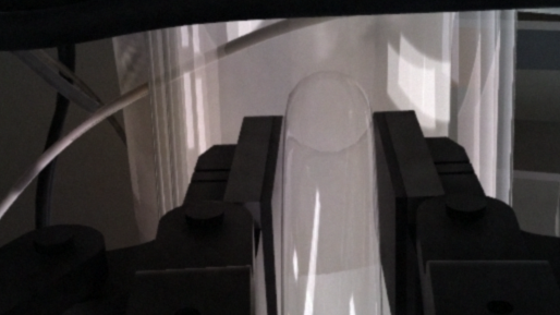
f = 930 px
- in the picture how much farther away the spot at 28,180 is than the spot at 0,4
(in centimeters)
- 16.2 centimetres
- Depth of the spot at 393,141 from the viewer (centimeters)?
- 14.3 centimetres
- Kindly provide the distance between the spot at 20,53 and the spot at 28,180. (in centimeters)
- 16.4 centimetres
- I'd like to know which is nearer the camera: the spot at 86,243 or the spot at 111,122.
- The spot at 86,243
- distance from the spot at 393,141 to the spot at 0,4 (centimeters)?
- 6.1 centimetres
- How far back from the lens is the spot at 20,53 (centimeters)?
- 13.3 centimetres
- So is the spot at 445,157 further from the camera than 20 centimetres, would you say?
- No
